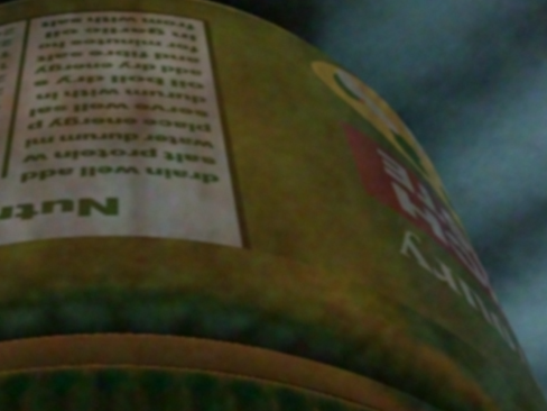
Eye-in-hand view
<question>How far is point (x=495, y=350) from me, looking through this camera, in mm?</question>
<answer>85</answer>
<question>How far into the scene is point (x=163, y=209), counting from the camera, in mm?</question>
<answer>79</answer>
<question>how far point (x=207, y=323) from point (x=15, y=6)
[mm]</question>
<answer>51</answer>
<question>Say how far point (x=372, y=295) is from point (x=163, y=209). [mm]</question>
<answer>13</answer>
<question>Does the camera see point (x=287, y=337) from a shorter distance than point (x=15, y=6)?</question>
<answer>yes</answer>
